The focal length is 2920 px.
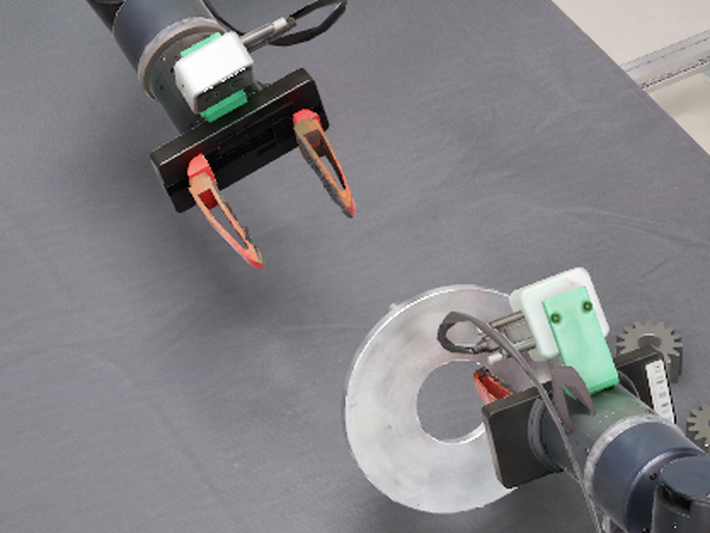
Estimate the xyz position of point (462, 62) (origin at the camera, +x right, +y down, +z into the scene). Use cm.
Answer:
(7.8, -14.8, 211.6)

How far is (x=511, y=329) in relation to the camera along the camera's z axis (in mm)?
1606

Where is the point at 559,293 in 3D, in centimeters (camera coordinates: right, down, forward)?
(11.2, 1.5, 161.0)

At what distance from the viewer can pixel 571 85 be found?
82.28 inches

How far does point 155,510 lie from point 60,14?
1.695 ft

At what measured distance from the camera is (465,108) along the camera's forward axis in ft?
6.815

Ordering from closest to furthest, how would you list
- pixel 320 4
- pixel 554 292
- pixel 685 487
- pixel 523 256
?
pixel 685 487 → pixel 554 292 → pixel 320 4 → pixel 523 256

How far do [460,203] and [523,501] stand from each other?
11.08 inches

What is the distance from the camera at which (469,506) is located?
1.720 m

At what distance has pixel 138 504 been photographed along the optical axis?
1807 millimetres

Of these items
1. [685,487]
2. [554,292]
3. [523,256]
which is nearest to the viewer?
[685,487]

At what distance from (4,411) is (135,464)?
10.1 centimetres

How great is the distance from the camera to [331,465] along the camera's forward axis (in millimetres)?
1824

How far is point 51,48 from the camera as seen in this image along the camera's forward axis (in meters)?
2.151

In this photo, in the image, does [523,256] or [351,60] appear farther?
[351,60]

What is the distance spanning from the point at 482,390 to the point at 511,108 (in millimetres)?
425

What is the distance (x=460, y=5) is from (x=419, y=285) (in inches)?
12.01

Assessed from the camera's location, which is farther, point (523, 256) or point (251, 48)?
point (523, 256)

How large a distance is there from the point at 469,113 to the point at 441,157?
2.03 inches

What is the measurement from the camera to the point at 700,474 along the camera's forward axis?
1510 millimetres

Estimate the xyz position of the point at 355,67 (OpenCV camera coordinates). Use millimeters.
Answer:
(0, -144, 2118)

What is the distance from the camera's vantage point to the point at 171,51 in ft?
5.810
